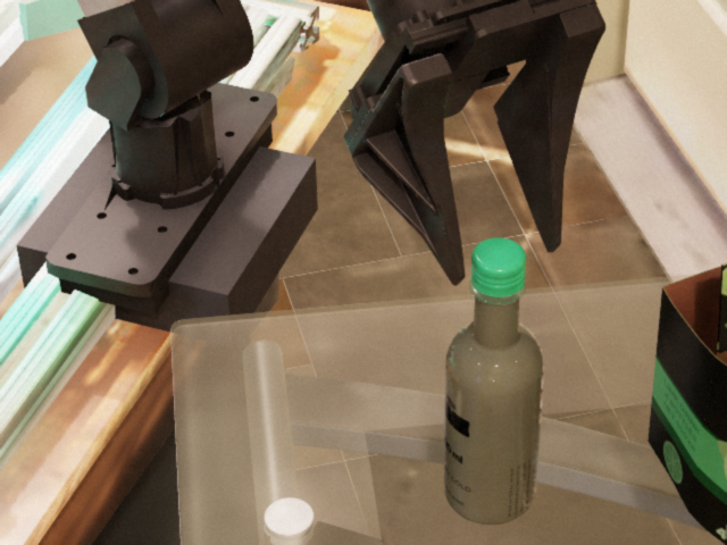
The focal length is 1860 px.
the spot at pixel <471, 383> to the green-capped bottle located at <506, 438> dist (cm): 3.9
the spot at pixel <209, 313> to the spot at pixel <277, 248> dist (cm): 7.5
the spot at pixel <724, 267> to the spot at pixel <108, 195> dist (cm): 42.2
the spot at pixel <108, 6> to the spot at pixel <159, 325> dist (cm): 20.5
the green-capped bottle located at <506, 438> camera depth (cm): 91.4
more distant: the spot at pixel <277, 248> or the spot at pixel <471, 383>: spot at pixel <277, 248>
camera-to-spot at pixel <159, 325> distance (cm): 112.8
